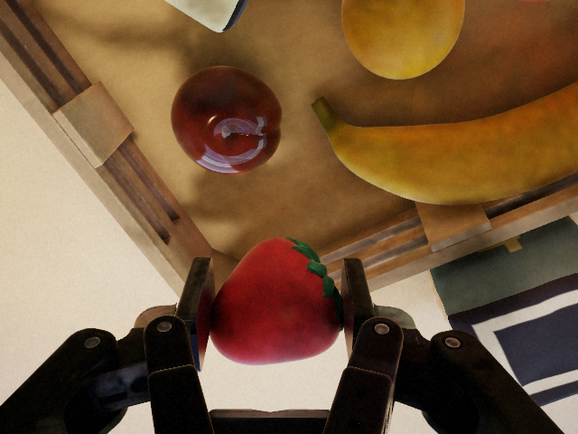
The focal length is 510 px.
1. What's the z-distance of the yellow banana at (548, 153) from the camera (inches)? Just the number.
9.4
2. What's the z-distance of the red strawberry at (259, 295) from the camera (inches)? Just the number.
6.6
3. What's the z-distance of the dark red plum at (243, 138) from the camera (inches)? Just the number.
9.4
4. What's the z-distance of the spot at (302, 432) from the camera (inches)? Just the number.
4.5
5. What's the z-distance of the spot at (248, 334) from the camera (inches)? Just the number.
6.7
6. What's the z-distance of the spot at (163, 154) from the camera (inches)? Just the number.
11.5
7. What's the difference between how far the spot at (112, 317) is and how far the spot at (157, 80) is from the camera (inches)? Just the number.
3.6
